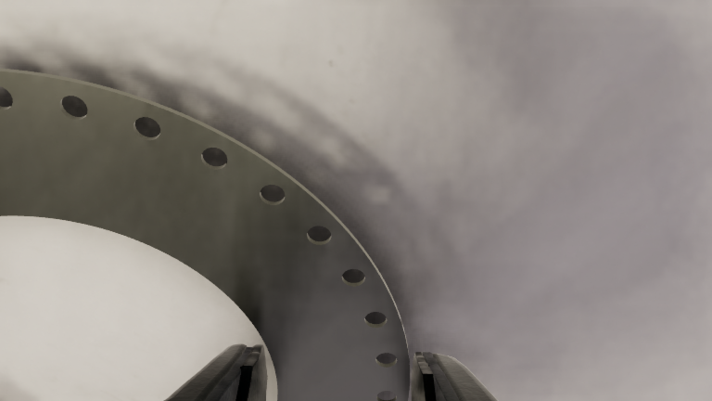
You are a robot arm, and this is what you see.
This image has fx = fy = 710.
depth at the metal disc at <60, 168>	116 millimetres
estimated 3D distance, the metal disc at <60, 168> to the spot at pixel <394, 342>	69 millimetres
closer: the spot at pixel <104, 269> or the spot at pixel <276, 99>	The spot at pixel <276, 99>
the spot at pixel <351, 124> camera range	128 millimetres
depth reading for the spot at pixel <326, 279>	129 millimetres
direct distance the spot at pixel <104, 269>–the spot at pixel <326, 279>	54 millimetres
